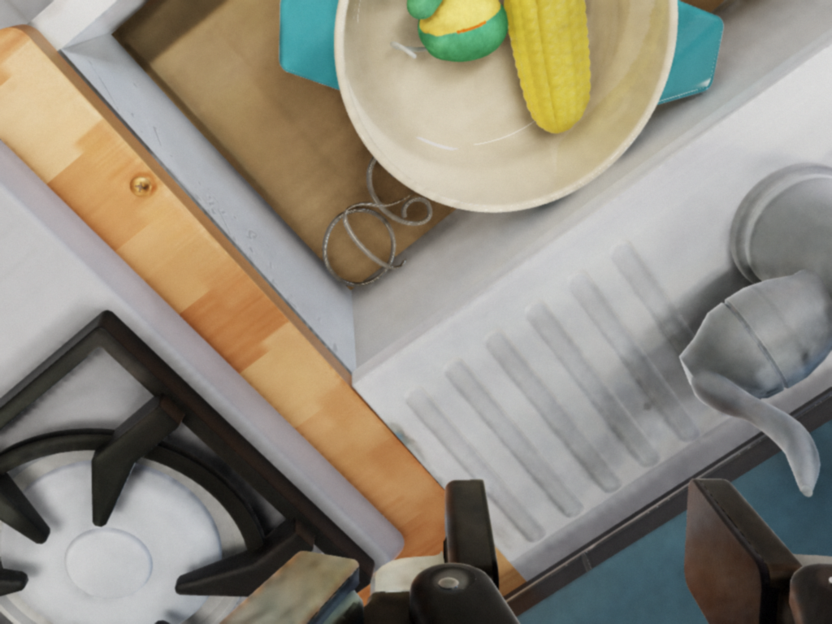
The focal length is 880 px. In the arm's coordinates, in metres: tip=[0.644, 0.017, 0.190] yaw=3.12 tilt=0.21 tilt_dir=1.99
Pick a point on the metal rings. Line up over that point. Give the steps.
Metal rings: at (356, 283)
Spot straight below the gripper: (444, 192)
Error right in the image ≈ -0.041 m
Error up in the image ≈ -0.040 m
Image right, in the arm's axes = (cos(yaw), sin(yaw)) = (cos(3.12), sin(3.12)) = (-1.000, 0.022)
Image up, in the arm's axes = (-sin(yaw), cos(yaw)) = (-0.022, -1.000)
Move = error right × image right + error up × image up = -0.041 × (-1.000, 0.022) + (-0.040) × (-0.022, -1.000) = (0.042, 0.039) m
Goal = tip + move = (0.644, 0.017) + (0.042, 0.039) = (0.686, 0.056) m
Length of the move = √(0.042² + 0.039²) = 0.057 m
Already lined up (within 0.02 m)? 0.057 ≥ 0.02, so no
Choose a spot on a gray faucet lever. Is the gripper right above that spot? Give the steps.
Gray faucet lever: at (745, 344)
Spot straight below the gripper: (444, 192)
Error right in the image ≈ 0.073 m
Error up in the image ≈ -0.008 m
Image right, in the arm's axes = (cos(yaw), sin(yaw)) = (cos(3.12), sin(3.12)) = (-1.000, 0.022)
Image up, in the arm's axes = (-sin(yaw), cos(yaw)) = (-0.022, -1.000)
Move = error right × image right + error up × image up = 0.073 × (-1.000, 0.022) + (-0.008) × (-0.022, -1.000) = (-0.073, 0.010) m
Goal = tip + move = (0.644, 0.017) + (-0.073, 0.010) = (0.571, 0.027) m
Length of the move = √((-0.073)² + 0.010²) = 0.074 m
Lined up (within 0.02 m)? 0.074 ≥ 0.02, so no
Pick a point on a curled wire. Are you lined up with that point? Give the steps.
Curled wire: at (399, 219)
Spot straight below the gripper: (444, 192)
Error right in the image ≈ -0.021 m
Error up in the image ≈ -0.009 m
Image right, in the arm's axes = (cos(yaw), sin(yaw)) = (cos(3.12), sin(3.12)) = (-1.000, 0.022)
Image up, in the arm's axes = (-sin(yaw), cos(yaw)) = (-0.022, -1.000)
Move = error right × image right + error up × image up = -0.021 × (-1.000, 0.022) + (-0.009) × (-0.022, -1.000) = (0.021, 0.009) m
Goal = tip + move = (0.644, 0.017) + (0.021, 0.009) = (0.665, 0.026) m
Length of the move = √(0.021² + 0.009²) = 0.023 m
Lined up (within 0.02 m)? 0.023 ≥ 0.02, so no
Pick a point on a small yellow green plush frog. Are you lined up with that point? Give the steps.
Small yellow green plush frog: at (467, 26)
Spot straight below the gripper: (444, 192)
Error right in the image ≈ 0.004 m
Error up in the image ≈ 0.074 m
Image right, in the arm's axes = (cos(yaw), sin(yaw)) = (cos(3.12), sin(3.12)) = (-1.000, 0.022)
Image up, in the arm's axes = (-sin(yaw), cos(yaw)) = (-0.022, -1.000)
Move = error right × image right + error up × image up = 0.004 × (-1.000, 0.022) + 0.074 × (-0.022, -1.000) = (-0.006, -0.074) m
Goal = tip + move = (0.644, 0.017) + (-0.006, -0.074) = (0.638, -0.057) m
Length of the move = √((-0.006)² + (-0.074)²) = 0.074 m
Lined up (within 0.02 m)? 0.074 ≥ 0.02, so no
